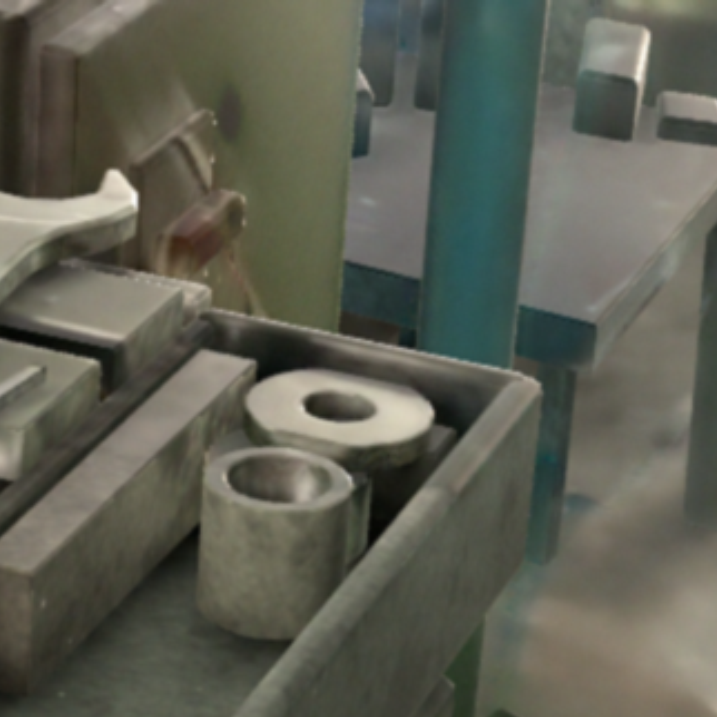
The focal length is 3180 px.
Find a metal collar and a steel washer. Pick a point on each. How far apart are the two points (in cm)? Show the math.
Metal collar: pixel (248, 573), depth ≈ 71.6 cm
Steel washer: pixel (283, 401), depth ≈ 77.4 cm
Difference across the image ≈ 3.9 cm
Depth difference = 77.4 - 71.6 = 5.8 cm
Total distance = √(difference across the image² + depth difference²) = √(3.9² + 5.8²) = 7.0 cm
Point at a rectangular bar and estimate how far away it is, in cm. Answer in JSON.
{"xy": [38, 613], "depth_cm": 68.7}
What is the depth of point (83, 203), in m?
0.81
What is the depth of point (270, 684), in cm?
63.4
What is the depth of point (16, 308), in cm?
77.4
